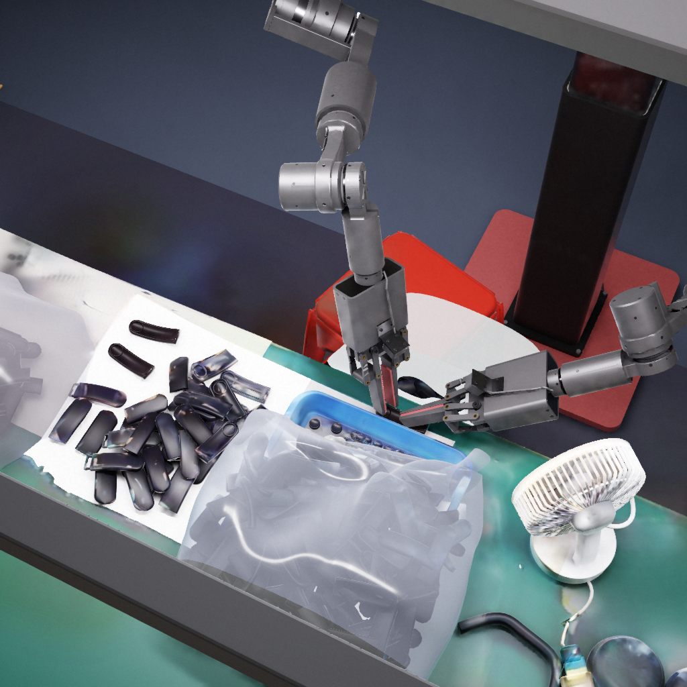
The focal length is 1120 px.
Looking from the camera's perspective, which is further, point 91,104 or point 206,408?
point 91,104

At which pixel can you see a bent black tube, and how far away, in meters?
(491, 617), 1.468 meters

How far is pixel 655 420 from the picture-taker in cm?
248.2

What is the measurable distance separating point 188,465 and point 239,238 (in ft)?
4.15

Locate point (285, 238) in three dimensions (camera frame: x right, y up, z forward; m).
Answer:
(-0.143, 0.259, 2.765)

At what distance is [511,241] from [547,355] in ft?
3.98

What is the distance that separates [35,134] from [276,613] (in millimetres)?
2629

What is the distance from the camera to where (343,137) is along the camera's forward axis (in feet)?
4.76

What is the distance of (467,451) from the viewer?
1625 millimetres

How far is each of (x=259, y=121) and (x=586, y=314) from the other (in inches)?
41.92

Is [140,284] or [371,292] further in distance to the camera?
[140,284]

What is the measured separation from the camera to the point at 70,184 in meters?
2.87

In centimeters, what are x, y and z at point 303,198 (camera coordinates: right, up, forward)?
(-4.9, 17.9, 138.4)

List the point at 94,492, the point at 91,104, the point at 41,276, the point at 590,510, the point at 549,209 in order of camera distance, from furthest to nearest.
1. the point at 91,104
2. the point at 549,209
3. the point at 41,276
4. the point at 94,492
5. the point at 590,510

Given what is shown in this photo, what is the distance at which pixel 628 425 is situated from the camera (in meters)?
2.48

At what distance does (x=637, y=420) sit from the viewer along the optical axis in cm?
248.2

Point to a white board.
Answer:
(92, 288)

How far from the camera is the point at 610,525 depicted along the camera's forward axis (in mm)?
1429

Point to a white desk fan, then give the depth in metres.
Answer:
(579,539), 1.448 metres

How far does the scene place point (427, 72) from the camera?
3067 mm
